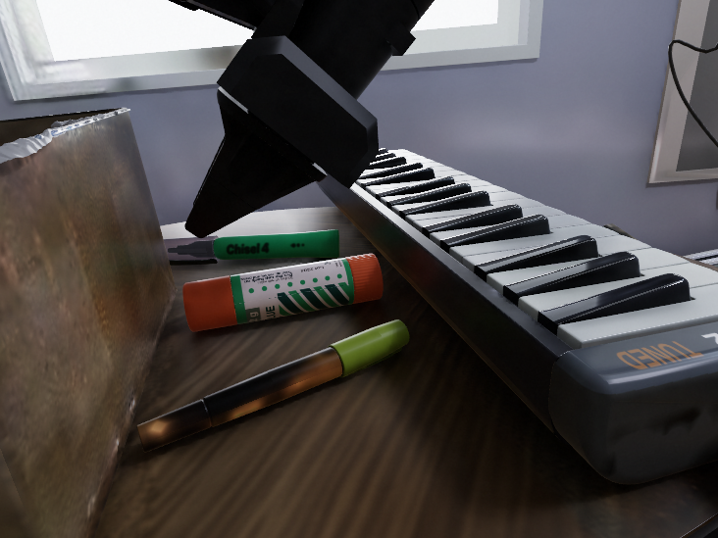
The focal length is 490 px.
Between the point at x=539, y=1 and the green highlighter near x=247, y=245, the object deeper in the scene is the point at x=539, y=1.
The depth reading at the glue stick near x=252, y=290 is 243mm.
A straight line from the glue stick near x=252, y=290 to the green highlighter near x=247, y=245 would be 93mm long.
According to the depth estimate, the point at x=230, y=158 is 229mm from the camera.
